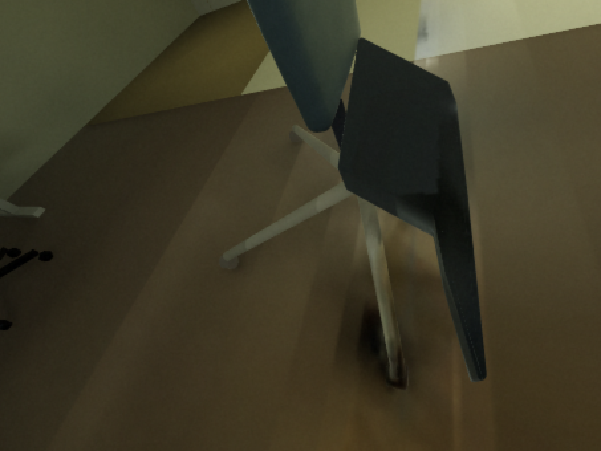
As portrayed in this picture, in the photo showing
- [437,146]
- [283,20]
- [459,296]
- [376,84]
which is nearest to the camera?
[459,296]

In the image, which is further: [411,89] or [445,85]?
[411,89]

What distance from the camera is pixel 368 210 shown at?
776 mm

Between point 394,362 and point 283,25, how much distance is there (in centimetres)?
70.5

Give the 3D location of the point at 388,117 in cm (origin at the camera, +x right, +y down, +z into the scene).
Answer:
(15.4, -18.8, 42.5)

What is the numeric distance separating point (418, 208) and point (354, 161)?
0.138m

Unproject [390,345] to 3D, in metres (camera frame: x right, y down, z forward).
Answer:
(0.224, 0.294, 0.611)

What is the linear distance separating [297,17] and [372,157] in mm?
240

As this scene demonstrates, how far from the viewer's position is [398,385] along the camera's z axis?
1.918 ft

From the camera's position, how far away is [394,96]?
453 mm

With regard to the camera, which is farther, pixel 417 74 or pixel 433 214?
pixel 417 74

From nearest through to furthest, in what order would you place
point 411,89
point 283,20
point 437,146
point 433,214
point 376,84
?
point 433,214, point 437,146, point 283,20, point 411,89, point 376,84

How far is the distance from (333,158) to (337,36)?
45.6 centimetres

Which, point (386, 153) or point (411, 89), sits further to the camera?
point (411, 89)

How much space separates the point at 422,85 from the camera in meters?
0.439

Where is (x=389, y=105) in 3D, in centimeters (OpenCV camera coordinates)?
(16.3, -21.8, 44.3)

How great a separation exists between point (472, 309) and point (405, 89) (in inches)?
16.02

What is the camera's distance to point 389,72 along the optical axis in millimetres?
507

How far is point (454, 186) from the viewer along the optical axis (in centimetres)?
30.0

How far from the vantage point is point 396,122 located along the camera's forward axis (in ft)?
1.341

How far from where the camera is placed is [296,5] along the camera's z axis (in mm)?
384

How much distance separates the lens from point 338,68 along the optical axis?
54.8 centimetres

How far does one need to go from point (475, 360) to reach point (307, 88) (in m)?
0.459
